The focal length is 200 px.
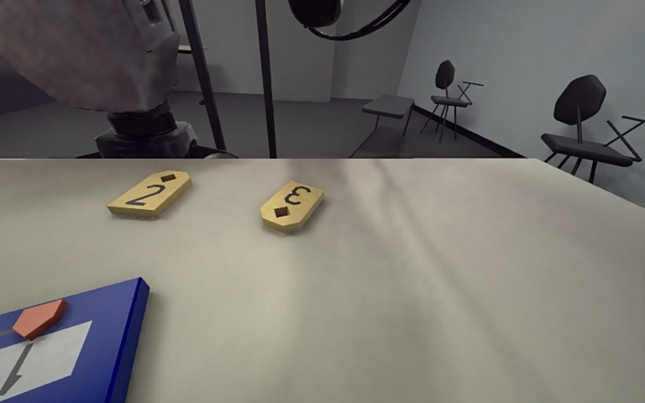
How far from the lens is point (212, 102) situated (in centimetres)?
100.2

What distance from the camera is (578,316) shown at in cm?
11.9

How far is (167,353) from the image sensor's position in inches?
3.61

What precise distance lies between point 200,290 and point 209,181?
0.120 m

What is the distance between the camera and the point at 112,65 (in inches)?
9.80

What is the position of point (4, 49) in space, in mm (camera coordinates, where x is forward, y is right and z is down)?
(228, -356, -171)

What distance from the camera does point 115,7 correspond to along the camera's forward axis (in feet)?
0.700

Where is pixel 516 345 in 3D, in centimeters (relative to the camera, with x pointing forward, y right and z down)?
(10.4, 9.9, 7.4)

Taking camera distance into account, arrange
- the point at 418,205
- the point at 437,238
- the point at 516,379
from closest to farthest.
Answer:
the point at 516,379 < the point at 437,238 < the point at 418,205

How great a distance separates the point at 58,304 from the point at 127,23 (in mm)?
298

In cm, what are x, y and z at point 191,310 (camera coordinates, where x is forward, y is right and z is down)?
(10.7, -6.9, 5.7)

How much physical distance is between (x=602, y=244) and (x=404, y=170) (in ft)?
0.563

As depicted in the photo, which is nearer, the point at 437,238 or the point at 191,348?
the point at 191,348

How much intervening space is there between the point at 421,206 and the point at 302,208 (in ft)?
0.374

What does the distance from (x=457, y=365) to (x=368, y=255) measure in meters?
0.069

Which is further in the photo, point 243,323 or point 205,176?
point 205,176

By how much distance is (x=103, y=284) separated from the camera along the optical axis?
11.4cm

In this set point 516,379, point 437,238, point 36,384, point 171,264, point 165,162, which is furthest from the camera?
point 165,162

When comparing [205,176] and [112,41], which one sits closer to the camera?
[205,176]

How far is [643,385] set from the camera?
0.309ft

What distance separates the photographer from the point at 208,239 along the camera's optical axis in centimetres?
14.4

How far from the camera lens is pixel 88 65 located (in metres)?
0.245

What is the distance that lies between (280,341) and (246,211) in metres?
0.104
